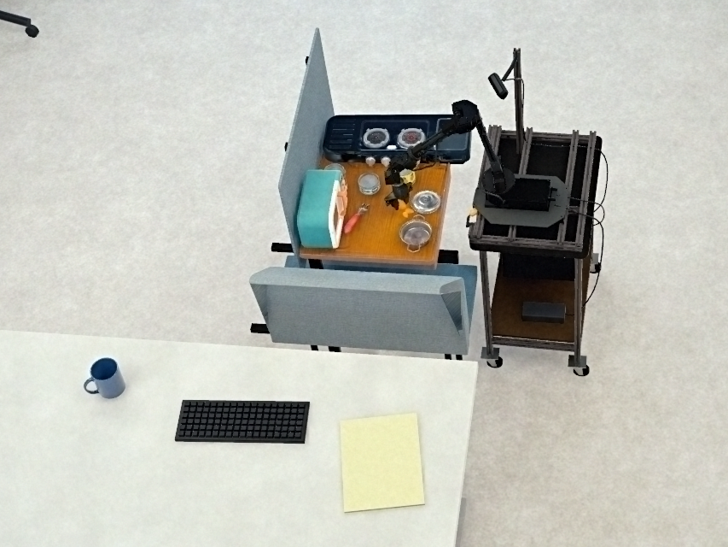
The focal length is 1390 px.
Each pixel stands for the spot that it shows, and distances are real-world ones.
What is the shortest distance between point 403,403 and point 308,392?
0.269 metres

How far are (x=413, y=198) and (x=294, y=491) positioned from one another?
1.068m

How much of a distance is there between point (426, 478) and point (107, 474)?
86.6 centimetres

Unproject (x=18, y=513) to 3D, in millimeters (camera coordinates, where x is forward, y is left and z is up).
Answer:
(3716, 923, -639)

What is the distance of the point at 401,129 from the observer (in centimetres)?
442.9

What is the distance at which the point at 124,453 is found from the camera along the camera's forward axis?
379.6cm

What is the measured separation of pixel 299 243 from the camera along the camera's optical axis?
166.90 inches

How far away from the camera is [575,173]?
14.192 feet

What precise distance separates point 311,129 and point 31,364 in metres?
1.110

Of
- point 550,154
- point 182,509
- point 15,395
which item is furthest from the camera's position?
point 550,154

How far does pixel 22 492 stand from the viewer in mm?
3754

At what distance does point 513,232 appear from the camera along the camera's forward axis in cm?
415.2

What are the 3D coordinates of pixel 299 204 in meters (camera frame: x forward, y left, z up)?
(4.206, 0.196, 0.208)

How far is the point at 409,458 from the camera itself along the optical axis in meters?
3.677

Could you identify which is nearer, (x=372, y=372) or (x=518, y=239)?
(x=372, y=372)

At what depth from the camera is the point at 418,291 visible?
3.924m

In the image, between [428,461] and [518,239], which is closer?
[428,461]
